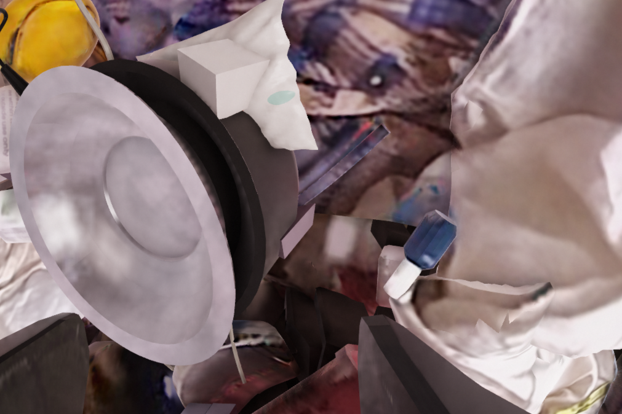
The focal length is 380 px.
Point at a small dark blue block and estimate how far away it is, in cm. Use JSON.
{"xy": [430, 234], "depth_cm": 15.1}
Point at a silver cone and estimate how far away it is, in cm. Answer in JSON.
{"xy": [155, 221], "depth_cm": 18.6}
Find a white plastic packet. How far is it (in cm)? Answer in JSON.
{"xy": [248, 44], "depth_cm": 13.5}
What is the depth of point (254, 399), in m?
0.276
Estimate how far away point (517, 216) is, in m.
0.136
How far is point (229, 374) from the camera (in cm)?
25.7
